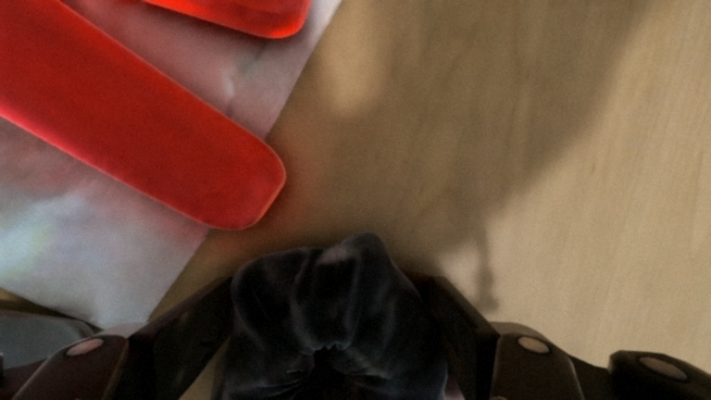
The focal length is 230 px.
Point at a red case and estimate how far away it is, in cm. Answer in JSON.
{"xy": [68, 66], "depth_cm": 6.6}
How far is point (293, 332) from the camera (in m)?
0.07
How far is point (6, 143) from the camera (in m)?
0.08
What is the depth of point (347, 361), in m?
0.07
